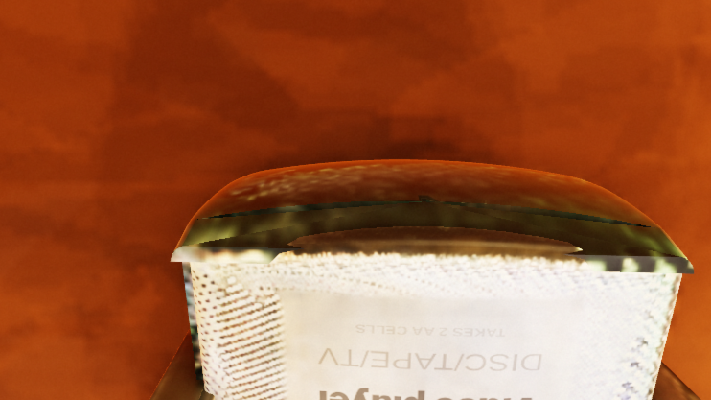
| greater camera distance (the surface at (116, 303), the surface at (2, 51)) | The surface at (116, 303) |
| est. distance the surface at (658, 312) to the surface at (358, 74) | 5.4 centimetres |
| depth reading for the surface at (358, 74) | 9.7 centimetres |
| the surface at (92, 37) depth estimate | 9.5 centimetres |
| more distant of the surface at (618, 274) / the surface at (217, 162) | The surface at (217, 162) |
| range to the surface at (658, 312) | 6.4 centimetres |
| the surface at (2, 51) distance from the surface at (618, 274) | 9.3 centimetres |
